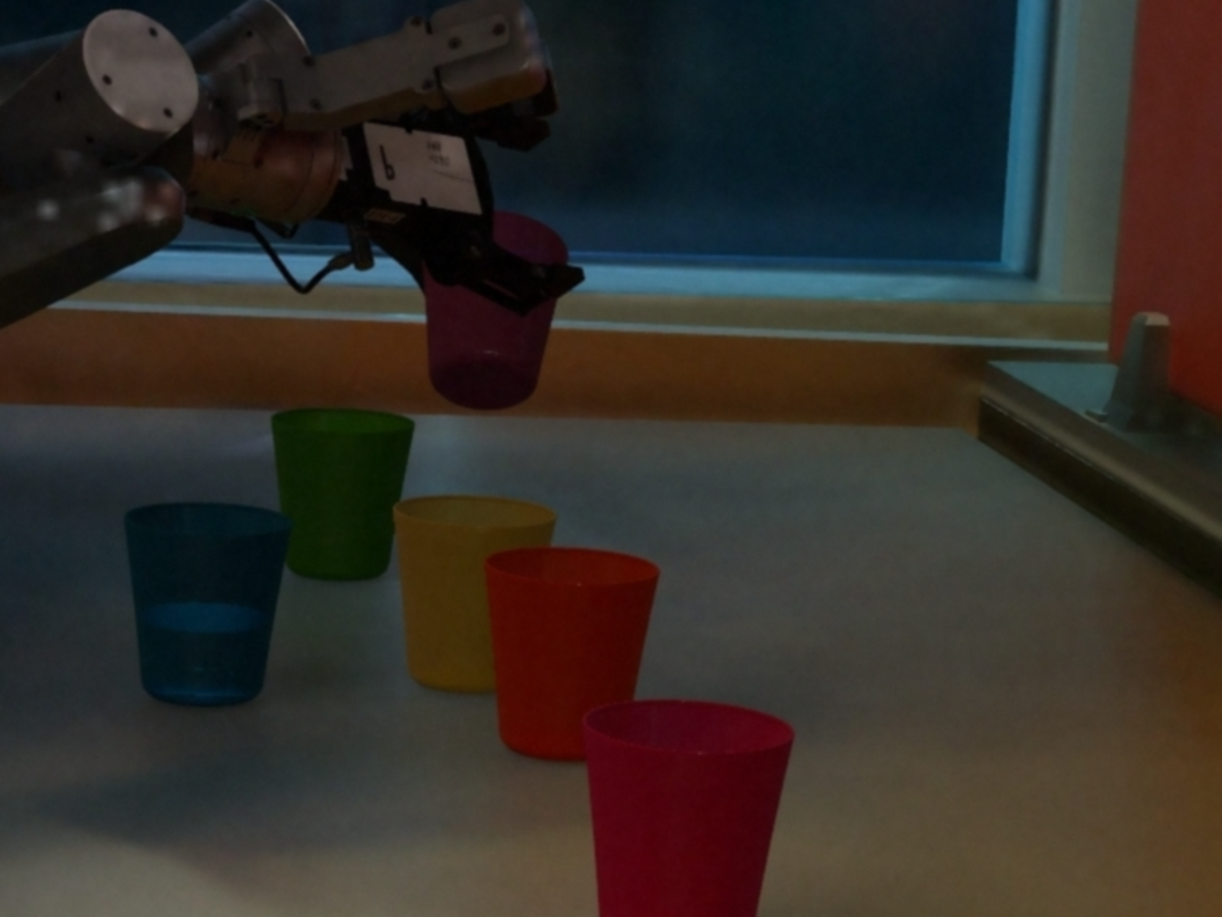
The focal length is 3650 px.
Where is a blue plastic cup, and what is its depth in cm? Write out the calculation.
Location: (197, 618)
Edge pixels: (135, 604), (275, 604)
Apparent size = 275 - 135 = 140 px
Real size: about 6.5 cm
Distance from the camera = focal length * real size / apparent size = 3650 * 6.5 / 140 = 169.5 cm
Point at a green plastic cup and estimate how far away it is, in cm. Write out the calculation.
Location: (337, 512)
Edge pixels: (279, 495), (401, 495)
Apparent size = 401 - 279 = 122 px
Real size: about 6.6 cm
Distance from the camera = focal length * real size / apparent size = 3650 * 6.6 / 122 = 197.5 cm
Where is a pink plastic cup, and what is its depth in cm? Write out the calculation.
Location: (667, 797)
Edge pixels: (591, 808), (778, 808)
Apparent size = 778 - 591 = 187 px
Real size: about 6.9 cm
Distance from the camera = focal length * real size / apparent size = 3650 * 6.9 / 187 = 134.7 cm
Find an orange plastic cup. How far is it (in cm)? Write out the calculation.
Location: (582, 636)
Edge pixels: (494, 654), (641, 654)
Apparent size = 641 - 494 = 147 px
Real size: about 6.6 cm
Distance from the camera = focal length * real size / apparent size = 3650 * 6.6 / 147 = 163.9 cm
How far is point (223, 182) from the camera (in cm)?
157.7
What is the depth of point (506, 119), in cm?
171.7
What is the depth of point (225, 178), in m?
1.575
